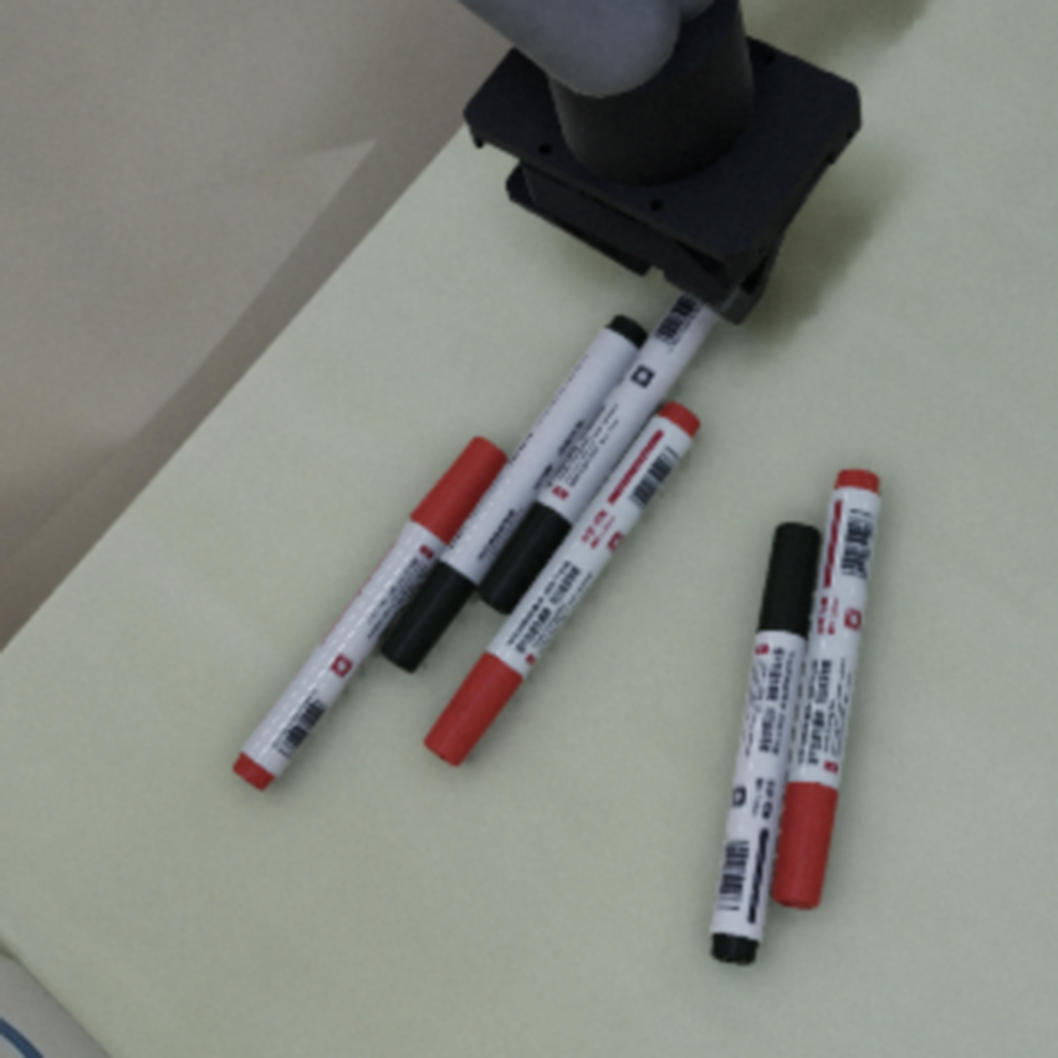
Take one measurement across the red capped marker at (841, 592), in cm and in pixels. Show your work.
Real size ≈ 10.1 cm
Edges: (813, 781), (860, 470)
Apparent size = √((860 − 813)² + (781 − 470)²) = 315 px
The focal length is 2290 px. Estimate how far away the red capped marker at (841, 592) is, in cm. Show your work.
Depth = focal length × real size / apparent size = 2290 × 10.1 / 315 = 73.4 cm
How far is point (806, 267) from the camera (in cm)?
76.1
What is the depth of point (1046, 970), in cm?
66.8
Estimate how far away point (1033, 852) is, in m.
0.680
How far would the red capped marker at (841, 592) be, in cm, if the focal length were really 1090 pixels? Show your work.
Depth = focal length × real size / apparent size = 1090 × 10.1 / 315 = 34.9 cm
